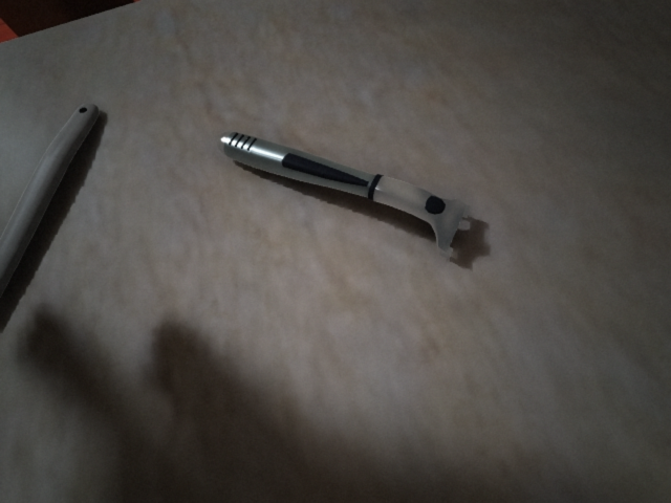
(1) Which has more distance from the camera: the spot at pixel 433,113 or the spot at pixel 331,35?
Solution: The spot at pixel 331,35 is deeper.
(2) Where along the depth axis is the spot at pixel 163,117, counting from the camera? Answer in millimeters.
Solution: The depth is 200 millimetres.
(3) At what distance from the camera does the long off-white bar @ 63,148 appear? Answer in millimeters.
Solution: It's about 187 millimetres away.
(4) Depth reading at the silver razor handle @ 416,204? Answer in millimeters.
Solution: About 140 millimetres from the camera.
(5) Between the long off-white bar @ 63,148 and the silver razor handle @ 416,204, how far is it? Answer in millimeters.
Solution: About 176 millimetres.
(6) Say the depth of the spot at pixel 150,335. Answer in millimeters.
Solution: Depth: 151 millimetres.
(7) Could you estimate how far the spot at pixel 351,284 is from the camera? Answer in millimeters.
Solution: Close to 149 millimetres.
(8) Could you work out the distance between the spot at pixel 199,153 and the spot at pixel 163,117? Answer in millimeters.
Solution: Best guess: 36 millimetres.
